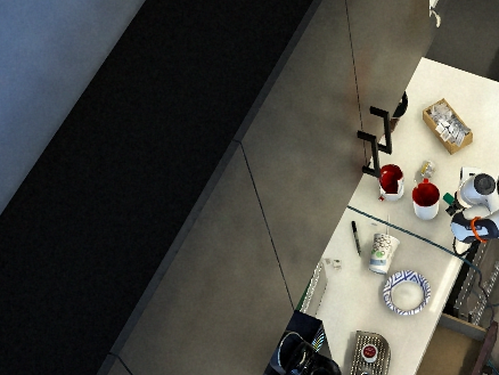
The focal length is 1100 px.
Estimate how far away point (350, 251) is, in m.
3.631
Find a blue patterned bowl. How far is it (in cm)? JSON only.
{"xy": [397, 293], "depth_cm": 354.5}
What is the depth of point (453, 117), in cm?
381.3
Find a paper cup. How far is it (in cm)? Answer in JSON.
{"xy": [387, 250], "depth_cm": 355.2}
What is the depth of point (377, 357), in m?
3.397
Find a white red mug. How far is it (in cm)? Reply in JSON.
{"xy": [391, 193], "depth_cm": 372.9}
